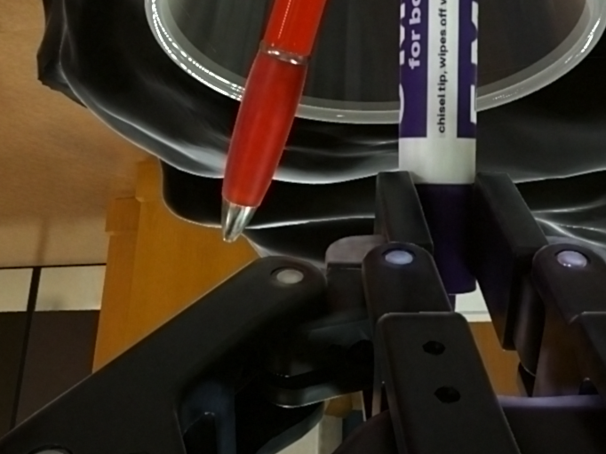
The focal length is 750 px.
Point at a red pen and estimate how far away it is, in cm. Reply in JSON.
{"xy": [278, 111], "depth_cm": 18.7}
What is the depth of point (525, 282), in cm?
13.1
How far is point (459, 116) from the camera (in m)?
0.162
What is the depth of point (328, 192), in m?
0.347
